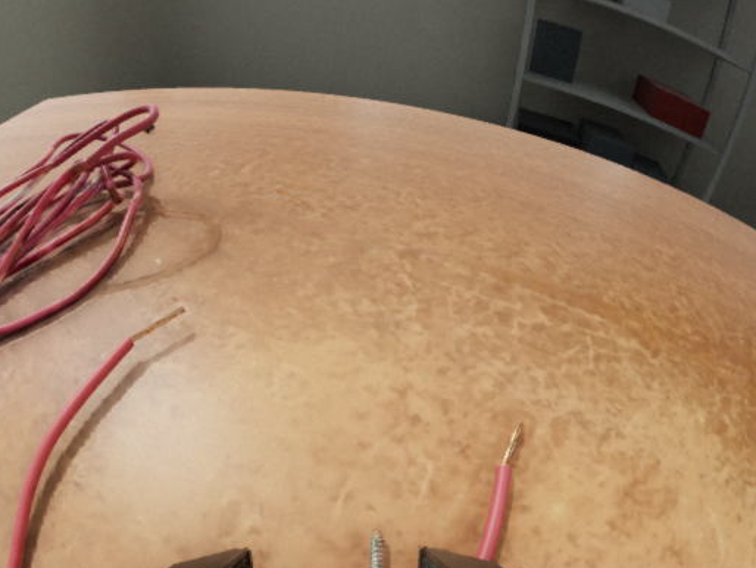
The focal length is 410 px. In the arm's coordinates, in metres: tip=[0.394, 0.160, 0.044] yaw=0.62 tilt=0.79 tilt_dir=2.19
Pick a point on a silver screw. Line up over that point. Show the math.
Silver screw: at (377, 549)
Where the gripper would land: (327, 567)
Error right in the image ≈ 0.010 m
Error up in the image ≈ 0.003 m
Image right, in the arm's axes = (cos(yaw), sin(yaw)) = (cos(0.62), sin(0.62)) = (0.814, 0.581)
Image up, in the arm's axes = (-sin(yaw), cos(yaw)) = (-0.581, 0.814)
Move = error right · image right + error up · image up = 0.010 · (0.814, 0.581) + 0.003 · (-0.581, 0.814) = (0.006, 0.008) m
New position = tip + move = (0.394, 0.160) + (0.006, 0.008) = (0.400, 0.168) m
Length of the move = √(0.006² + 0.008²) = 0.010 m
Lined up before the move (within 0.02 m)? 0.010 < 0.02, so yes
